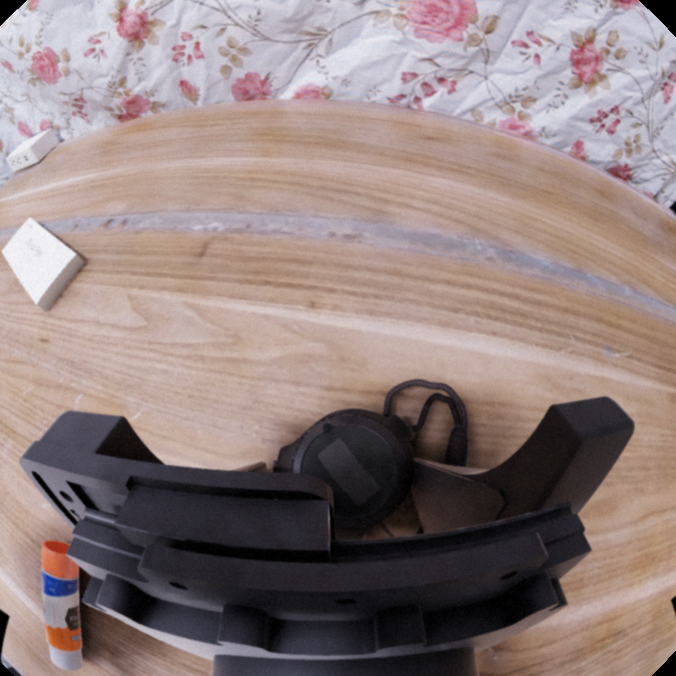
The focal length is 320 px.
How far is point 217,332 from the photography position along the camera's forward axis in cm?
19.3

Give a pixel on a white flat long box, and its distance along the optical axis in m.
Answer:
(39, 247), 0.222 m

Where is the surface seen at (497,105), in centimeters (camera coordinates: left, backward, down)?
(-21.4, -30.9, -31.2)

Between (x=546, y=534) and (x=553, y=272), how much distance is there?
0.824 feet

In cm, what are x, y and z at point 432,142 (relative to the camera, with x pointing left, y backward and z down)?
(-10.6, -29.7, -21.7)

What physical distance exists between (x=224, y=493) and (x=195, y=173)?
33.2 cm

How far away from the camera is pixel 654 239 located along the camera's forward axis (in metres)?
0.254

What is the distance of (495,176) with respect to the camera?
0.273 metres

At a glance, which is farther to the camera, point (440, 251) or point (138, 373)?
point (440, 251)

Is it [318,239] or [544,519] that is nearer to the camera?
[544,519]

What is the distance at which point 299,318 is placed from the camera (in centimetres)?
19.7

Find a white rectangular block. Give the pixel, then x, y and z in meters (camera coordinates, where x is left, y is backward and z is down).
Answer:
[31, 148], at (0.604, -0.333, -0.383)

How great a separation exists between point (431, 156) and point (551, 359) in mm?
230

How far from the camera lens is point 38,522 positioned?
5.00 inches

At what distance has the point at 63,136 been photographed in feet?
1.300

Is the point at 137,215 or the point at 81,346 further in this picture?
the point at 137,215

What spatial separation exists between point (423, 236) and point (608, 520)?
9.87 inches

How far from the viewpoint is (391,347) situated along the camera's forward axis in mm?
188

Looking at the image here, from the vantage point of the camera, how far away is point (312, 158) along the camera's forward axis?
0.909 ft
